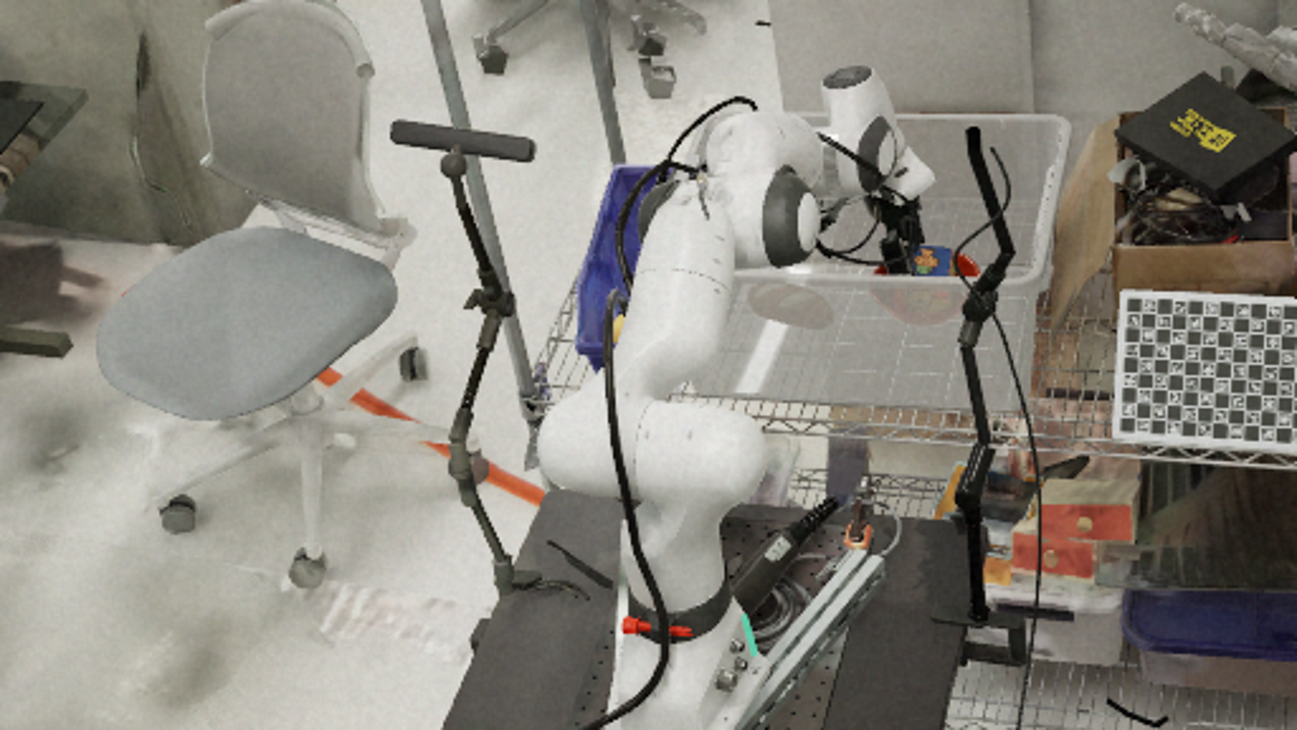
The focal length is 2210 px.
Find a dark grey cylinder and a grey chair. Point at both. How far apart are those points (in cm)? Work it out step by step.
Dark grey cylinder: at (784, 551), depth ≈ 274.7 cm
Grey chair: at (284, 115), depth ≈ 395.5 cm
Gap across the image ≈ 106.2 cm
Depth gap = 395.5 - 274.7 = 120.8 cm
Straight-line distance = √(gap across the image² + depth gap²) = √(106.2² + 120.8²) = 160.8 cm
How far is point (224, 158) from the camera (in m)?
4.071
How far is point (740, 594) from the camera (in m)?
2.696
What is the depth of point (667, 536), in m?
2.416
